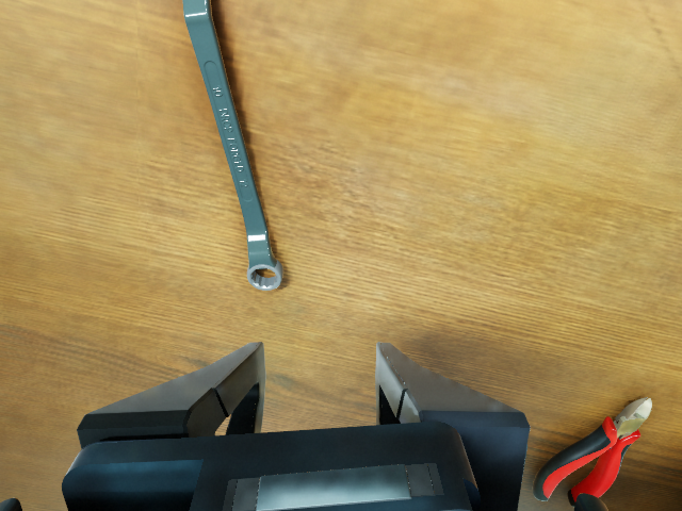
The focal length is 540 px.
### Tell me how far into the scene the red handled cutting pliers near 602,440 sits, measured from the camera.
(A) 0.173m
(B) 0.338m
B

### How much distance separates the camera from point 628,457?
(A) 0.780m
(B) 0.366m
B

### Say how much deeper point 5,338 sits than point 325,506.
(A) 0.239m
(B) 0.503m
A

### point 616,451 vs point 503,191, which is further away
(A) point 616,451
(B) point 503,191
A

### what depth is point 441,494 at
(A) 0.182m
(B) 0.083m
B

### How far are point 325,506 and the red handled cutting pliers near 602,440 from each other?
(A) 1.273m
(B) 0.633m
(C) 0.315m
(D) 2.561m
C

